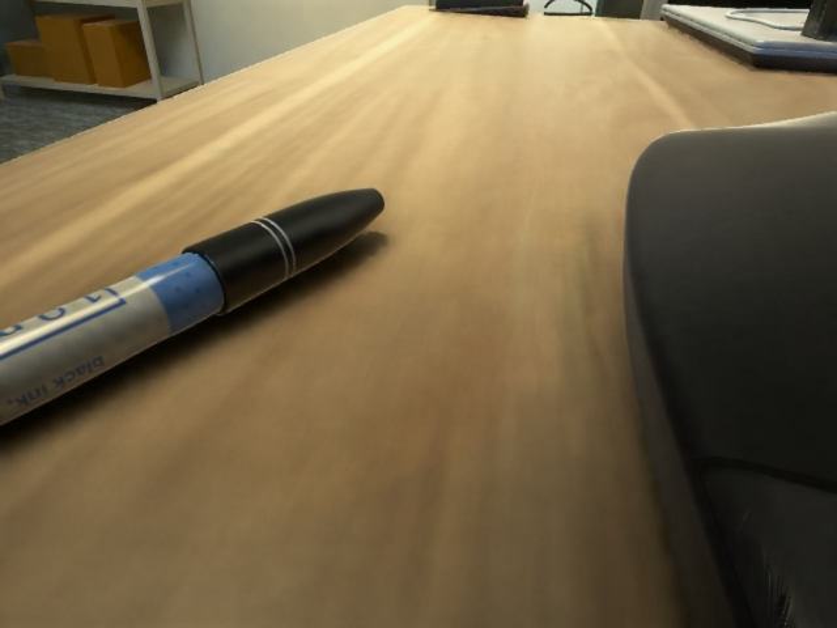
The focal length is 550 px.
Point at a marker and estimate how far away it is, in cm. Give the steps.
Location: (164, 292)
Opposite edges: (82, 297), (116, 364)
Span in the image = √((116 − 82)² + (364 − 297)²) = 75 px
Physical span ≈ 1.2 cm
Distance = focal length × physical span / span in the image = 550 × 1.2 / 75 = 8.8 cm
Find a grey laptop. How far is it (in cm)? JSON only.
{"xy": [815, 52], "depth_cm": 36.3}
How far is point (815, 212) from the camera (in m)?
0.10
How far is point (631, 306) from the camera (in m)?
0.10
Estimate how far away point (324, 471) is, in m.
0.07
